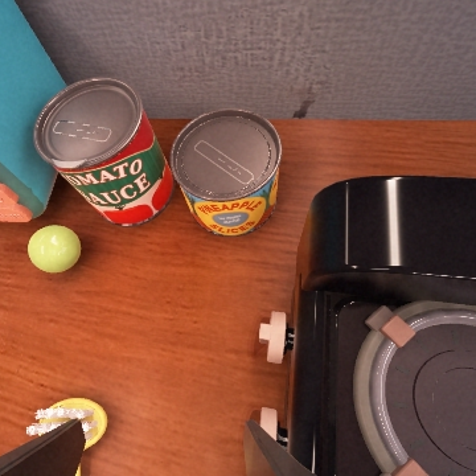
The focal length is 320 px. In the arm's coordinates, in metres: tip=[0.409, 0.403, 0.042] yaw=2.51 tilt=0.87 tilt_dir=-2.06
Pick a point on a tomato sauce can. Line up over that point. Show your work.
Tomato sauce can: at (127, 200)
Going straight down, the gripper lands at: (209, 403)
Offset right in the image ≈ -0.049 m
Offset up in the image ≈ 0.125 m
Image right, in the arm's axes = (cos(yaw), sin(yaw)) = (cos(2.51), sin(2.51)) = (-0.807, 0.590)
Image up, in the arm's axes = (-sin(yaw), cos(yaw)) = (-0.590, -0.807)
Move = offset right × image right + offset up × image up = -0.049 × (-0.807, 0.590) + 0.125 × (-0.590, -0.807) = (-0.034, -0.130) m
New position = tip + move = (0.409, 0.403) + (-0.034, -0.130) = (0.375, 0.273) m
Distance to move = √((-0.034)² + (-0.130)²) = 0.134 m
Already lined up (within 0.02 m)? 0.134 ≥ 0.02, so no
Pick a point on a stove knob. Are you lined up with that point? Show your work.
Stove knob: at (275, 348)
Going straight down, the gripper lands at: (209, 403)
Offset right in the image ≈ 0.040 m
Offset up in the image ≈ 0.029 m
Image right, in the arm's axes = (cos(yaw), sin(yaw)) = (cos(2.51), sin(2.51)) = (-0.807, 0.590)
Image up, in the arm's axes = (-sin(yaw), cos(yaw)) = (-0.590, -0.807)
Move = offset right × image right + offset up × image up = 0.040 × (-0.807, 0.590) + 0.029 × (-0.590, -0.807) = (-0.049, 0.000) m
New position = tip + move = (0.409, 0.403) + (-0.049, 0.000) = (0.360, 0.403) m
Distance to move = √((-0.049)² + 0.000²) = 0.049 m
Lined up (within 0.02 m)? 0.049 ≥ 0.02, so no
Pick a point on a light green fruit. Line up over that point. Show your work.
Light green fruit: at (52, 253)
Going straight down, the gripper lands at: (209, 403)
Offset right in the image ≈ -0.102 m
Offset up in the image ≈ 0.092 m
Image right, in the arm's axes = (cos(yaw), sin(yaw)) = (cos(2.51), sin(2.51)) = (-0.807, 0.590)
Image up, in the arm's axes = (-sin(yaw), cos(yaw)) = (-0.590, -0.807)
Move = offset right × image right + offset up × image up = -0.102 × (-0.807, 0.590) + 0.092 × (-0.590, -0.807) = (0.028, -0.134) m
New position = tip + move = (0.409, 0.403) + (0.028, -0.134) = (0.437, 0.269) m
Distance to move = √(0.028² + (-0.134)²) = 0.137 m
Already lined up (within 0.02 m)? 0.137 ≥ 0.02, so no
